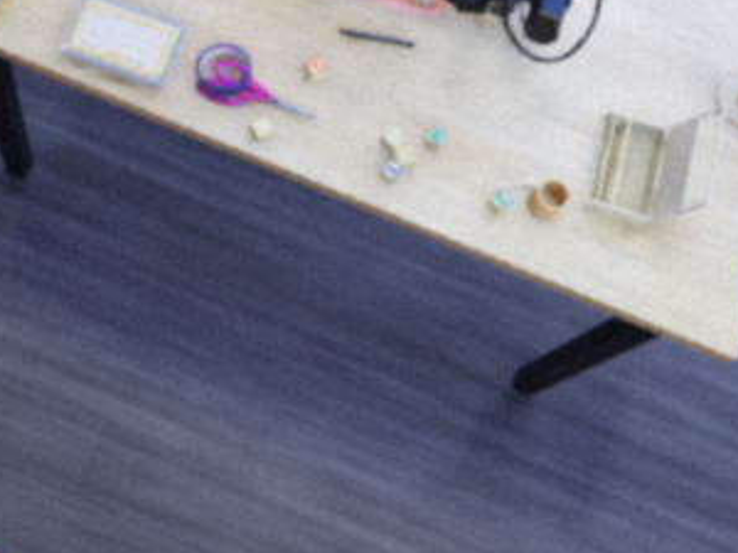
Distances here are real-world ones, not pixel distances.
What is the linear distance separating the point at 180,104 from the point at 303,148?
0.720ft

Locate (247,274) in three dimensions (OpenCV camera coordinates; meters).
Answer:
(-0.291, -0.005, 2.849)

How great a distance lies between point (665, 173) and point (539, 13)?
353mm

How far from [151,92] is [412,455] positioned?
47.54 inches

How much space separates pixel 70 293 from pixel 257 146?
0.97 meters

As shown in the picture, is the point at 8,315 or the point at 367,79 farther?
the point at 8,315

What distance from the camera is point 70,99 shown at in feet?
9.42

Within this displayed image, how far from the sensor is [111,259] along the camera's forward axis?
9.168 feet

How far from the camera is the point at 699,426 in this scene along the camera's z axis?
9.745ft

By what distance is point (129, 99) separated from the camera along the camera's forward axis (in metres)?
1.96

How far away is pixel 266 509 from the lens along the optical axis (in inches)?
107.26

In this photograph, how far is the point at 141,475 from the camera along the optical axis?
2.69 m

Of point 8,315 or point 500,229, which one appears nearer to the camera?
point 500,229

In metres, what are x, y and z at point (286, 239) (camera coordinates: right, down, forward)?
(-0.199, -0.089, 2.889)

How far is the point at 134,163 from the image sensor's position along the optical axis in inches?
112.69

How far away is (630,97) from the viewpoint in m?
2.13

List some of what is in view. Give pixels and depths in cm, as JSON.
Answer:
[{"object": "clear plastic box", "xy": [148, 62], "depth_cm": 193.6}]
